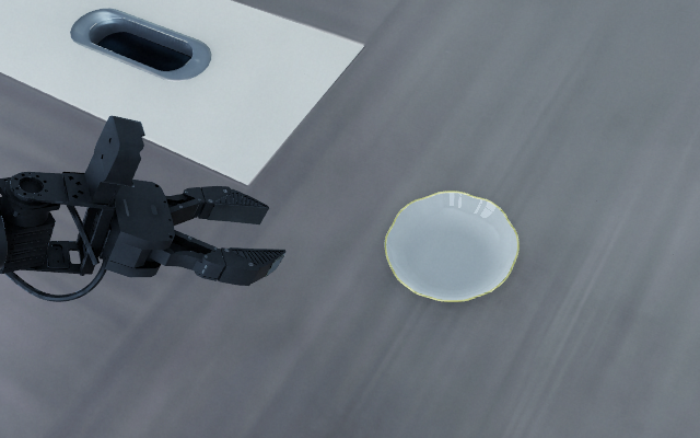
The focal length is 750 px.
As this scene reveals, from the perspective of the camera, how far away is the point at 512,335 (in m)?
0.84

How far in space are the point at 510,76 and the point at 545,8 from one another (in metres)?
0.15

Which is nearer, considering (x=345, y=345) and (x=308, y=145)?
(x=345, y=345)

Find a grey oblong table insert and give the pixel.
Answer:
(113,22)

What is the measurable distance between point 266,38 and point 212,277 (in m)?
0.55

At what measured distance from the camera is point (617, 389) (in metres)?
0.79

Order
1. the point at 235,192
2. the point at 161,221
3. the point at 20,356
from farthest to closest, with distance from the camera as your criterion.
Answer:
the point at 20,356, the point at 235,192, the point at 161,221

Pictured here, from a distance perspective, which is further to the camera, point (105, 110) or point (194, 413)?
point (105, 110)

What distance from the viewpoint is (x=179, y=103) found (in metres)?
1.11

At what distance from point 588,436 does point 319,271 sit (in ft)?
1.17

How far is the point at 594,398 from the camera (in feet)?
2.59

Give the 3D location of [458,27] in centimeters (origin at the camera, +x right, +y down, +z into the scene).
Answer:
(16.5, -29.0, 114.1)

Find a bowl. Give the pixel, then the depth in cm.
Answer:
[467, 253], 90.7 cm

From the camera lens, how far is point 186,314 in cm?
90.4

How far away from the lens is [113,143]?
25.76 inches

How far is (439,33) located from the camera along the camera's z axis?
1.14 m

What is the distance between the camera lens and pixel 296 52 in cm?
115.1

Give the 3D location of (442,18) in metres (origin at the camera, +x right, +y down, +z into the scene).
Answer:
(0.143, -0.310, 1.158)

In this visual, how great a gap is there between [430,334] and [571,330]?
156mm
